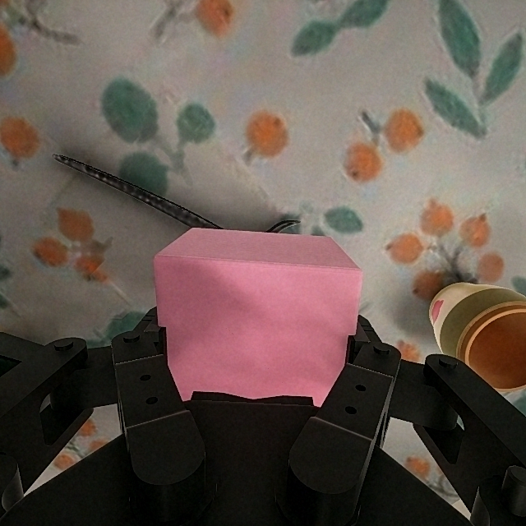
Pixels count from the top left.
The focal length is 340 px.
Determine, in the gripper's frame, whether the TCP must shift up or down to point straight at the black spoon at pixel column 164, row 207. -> up
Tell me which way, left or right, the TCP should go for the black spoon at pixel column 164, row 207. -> left
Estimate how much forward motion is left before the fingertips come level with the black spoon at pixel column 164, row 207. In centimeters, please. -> 7
